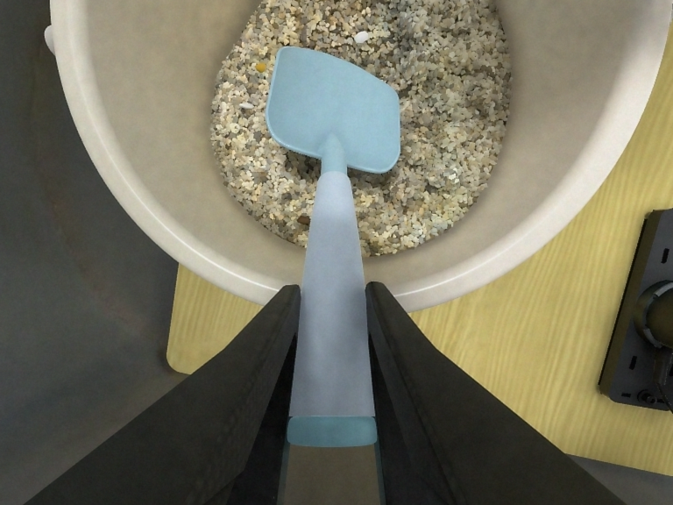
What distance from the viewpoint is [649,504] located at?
0.853ft

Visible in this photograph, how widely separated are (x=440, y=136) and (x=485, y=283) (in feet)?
0.30

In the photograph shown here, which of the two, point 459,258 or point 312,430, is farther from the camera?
point 459,258

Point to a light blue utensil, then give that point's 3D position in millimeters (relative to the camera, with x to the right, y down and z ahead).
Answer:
(327, 373), at (-2, 30, 67)

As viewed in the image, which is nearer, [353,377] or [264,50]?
[353,377]

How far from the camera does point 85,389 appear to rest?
0.23 metres

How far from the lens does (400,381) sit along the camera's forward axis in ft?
0.14

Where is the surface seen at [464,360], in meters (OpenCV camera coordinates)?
(0.139, 0.118, 0.289)

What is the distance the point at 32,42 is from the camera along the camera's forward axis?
5.91 inches

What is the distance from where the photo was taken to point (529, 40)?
13.7 centimetres

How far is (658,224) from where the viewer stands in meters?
0.25

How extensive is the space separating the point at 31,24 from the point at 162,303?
25.1 centimetres

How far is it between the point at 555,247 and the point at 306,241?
268 millimetres

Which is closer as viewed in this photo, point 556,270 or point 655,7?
point 655,7

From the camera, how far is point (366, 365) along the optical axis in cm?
7.2

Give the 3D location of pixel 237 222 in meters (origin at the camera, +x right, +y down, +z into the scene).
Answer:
(-0.058, -0.018, 0.155)

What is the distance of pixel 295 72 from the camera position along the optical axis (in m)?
0.15

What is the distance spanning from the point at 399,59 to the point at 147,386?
0.37 metres
